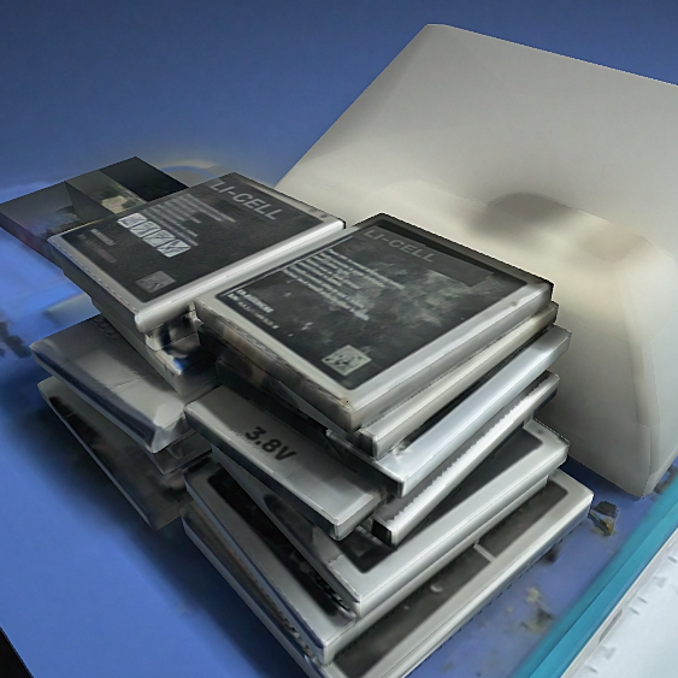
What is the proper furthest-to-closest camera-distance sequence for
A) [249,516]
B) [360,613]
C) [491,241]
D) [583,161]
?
[583,161], [491,241], [249,516], [360,613]

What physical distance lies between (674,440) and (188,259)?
12.8cm

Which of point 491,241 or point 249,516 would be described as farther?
point 491,241

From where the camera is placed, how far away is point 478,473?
0.493 ft

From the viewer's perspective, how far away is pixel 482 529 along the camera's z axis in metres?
0.15

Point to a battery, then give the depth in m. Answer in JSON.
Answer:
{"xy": [287, 469], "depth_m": 0.137}

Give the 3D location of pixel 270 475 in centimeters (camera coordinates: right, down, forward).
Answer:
(-1.3, 2.7, 13.7)

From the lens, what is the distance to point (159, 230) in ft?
0.61

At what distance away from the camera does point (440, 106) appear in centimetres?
26.9

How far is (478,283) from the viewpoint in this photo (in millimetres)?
156

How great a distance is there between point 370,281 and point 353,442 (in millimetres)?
42

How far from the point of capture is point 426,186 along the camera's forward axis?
0.725ft

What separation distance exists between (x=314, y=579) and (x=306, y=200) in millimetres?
139

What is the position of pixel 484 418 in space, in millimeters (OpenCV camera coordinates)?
(30, 16, 142)

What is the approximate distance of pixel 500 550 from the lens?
152 mm

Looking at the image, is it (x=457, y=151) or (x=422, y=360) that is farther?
(x=457, y=151)

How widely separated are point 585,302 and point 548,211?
3.8 centimetres

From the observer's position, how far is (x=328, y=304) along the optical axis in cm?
15.2
